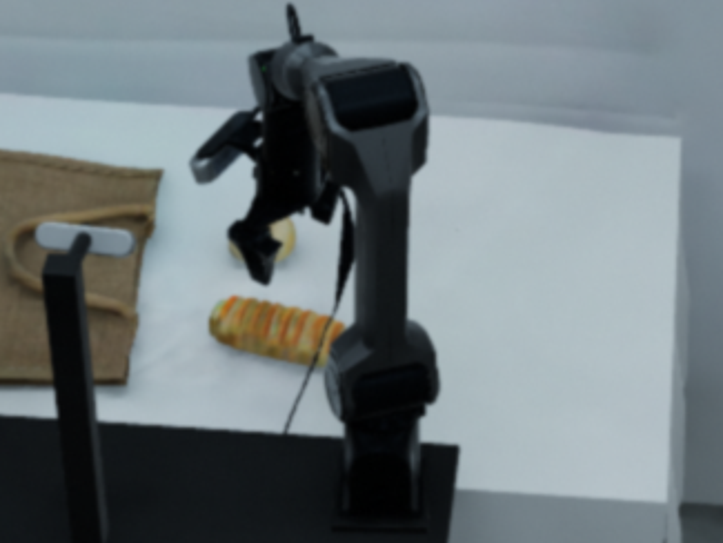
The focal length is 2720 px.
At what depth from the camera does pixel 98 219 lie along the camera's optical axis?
3.061m

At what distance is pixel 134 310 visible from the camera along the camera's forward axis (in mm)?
2927

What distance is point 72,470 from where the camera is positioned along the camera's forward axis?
249.6 cm

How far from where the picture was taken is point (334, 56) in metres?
2.502

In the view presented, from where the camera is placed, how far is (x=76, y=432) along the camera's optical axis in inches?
97.09

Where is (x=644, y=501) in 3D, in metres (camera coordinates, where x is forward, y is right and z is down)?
(2.723, 0.284, 0.231)

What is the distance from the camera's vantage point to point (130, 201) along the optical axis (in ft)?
10.146

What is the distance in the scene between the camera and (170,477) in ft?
8.656

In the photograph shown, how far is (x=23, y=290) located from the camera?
2.974 m

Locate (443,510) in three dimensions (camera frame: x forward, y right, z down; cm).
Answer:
(259.7, 7.9, 22.9)

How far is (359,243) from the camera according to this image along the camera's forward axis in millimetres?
2432
